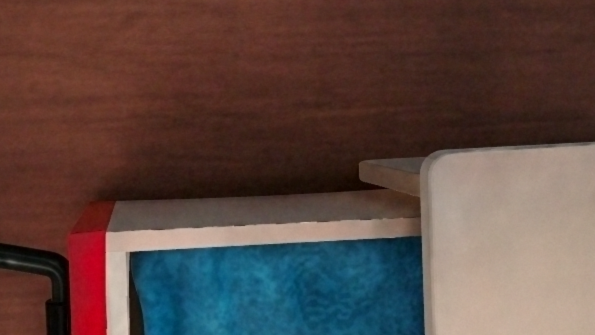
Give me the depth of the spot at pixel (241, 268). Reply in plain English. Answer: The spot at pixel (241, 268) sits about 26.6cm away.
What's the range from the camera to the spot at pixel (109, 239)? Reply in plain English. Answer: Approximately 21.9cm.
From the camera, how far is the spot at pixel (109, 279)? Reply in plain English. Answer: Depth: 21.9cm.
how far between the spot at pixel (397, 19) and the spot at pixel (473, 269)
Reply in plain English. Answer: Somewhere around 13.0cm.
Range to the spot at pixel (83, 244)? Reply in plain English. Answer: About 21.7cm.
